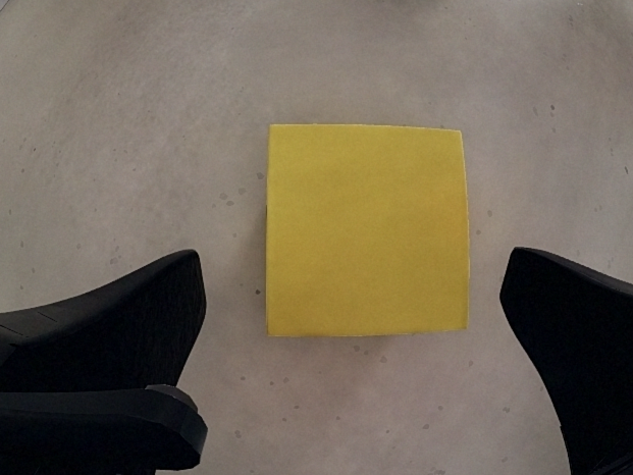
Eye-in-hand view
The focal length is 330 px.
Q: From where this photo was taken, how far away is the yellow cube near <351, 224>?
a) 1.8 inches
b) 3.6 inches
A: b
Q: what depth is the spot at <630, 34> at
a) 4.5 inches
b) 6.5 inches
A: b
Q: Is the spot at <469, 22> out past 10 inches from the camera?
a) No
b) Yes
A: a
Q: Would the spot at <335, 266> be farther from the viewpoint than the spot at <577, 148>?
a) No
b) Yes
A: a
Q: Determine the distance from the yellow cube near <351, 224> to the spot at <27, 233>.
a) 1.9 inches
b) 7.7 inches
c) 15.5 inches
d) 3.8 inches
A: b
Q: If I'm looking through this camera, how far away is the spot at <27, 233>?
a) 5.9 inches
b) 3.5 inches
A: a
